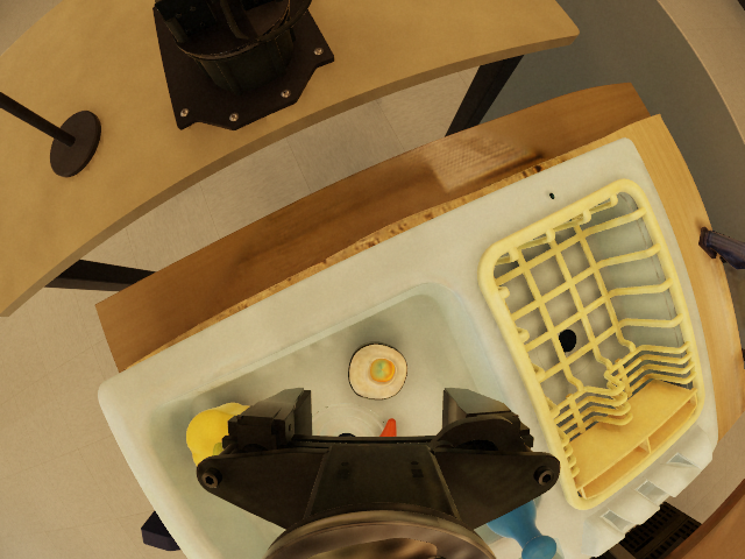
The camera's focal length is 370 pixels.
In gripper terms, how much left/right and up/down until the tool tip points at the yellow dish rack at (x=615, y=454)? Answer in a sentence.
=> Translate 15.3 centimeters right and 5.3 centimeters down.
Vertical misalignment, gripper frame, to point (x=141, y=114): how much and which way? Answer in a sentence.
=> Nudge it 22.9 centimeters up.
Give the along-axis distance from the fingertip plane to the yellow dish rack. Tell me briefly.
=> Around 3.4 centimeters forward.
